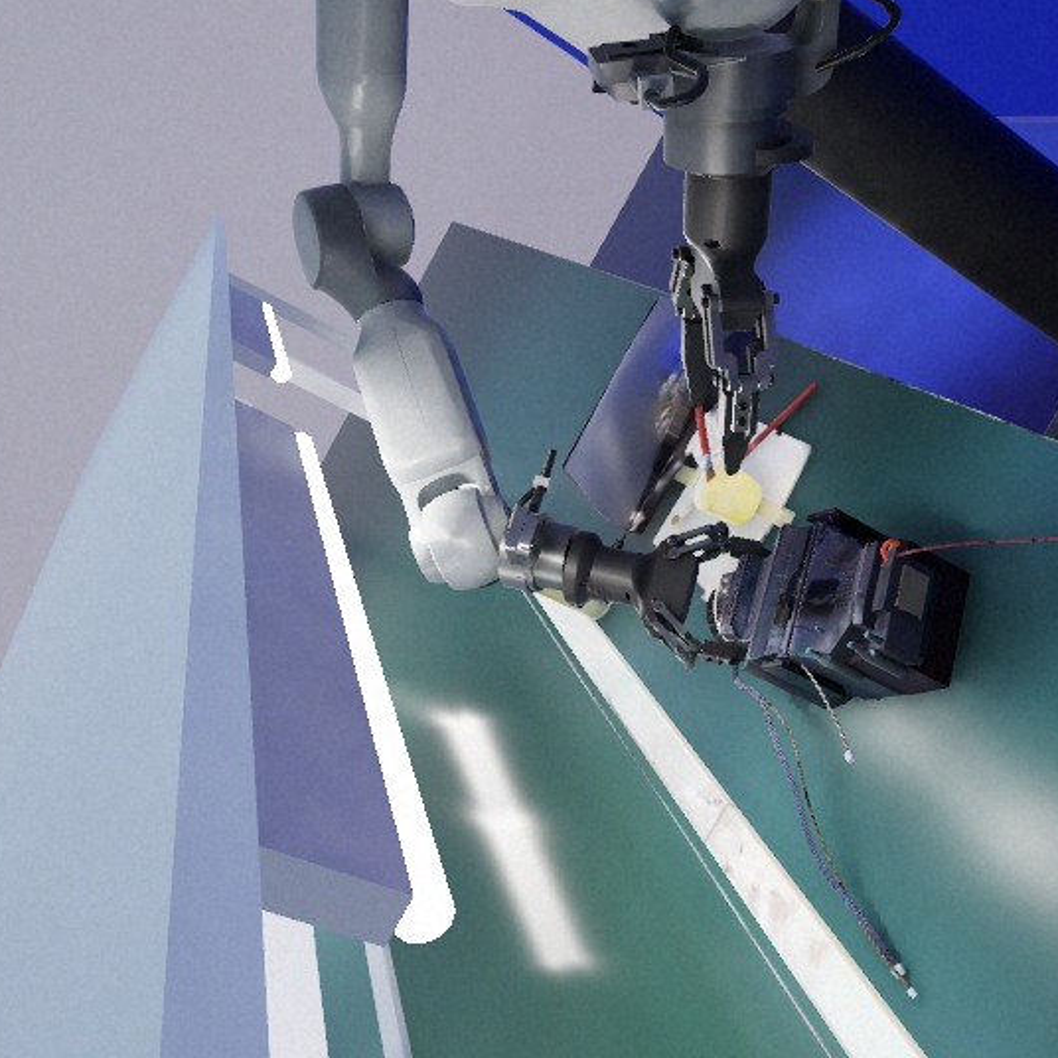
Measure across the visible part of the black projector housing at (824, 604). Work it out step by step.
Actual size ≈ 20.5 cm
Endpoints: (738, 565), (953, 664)
Size in the image = √((953 − 738)² + (664 − 565)²) = 237 px
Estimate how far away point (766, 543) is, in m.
1.216
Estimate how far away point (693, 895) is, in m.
1.064
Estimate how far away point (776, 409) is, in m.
1.320
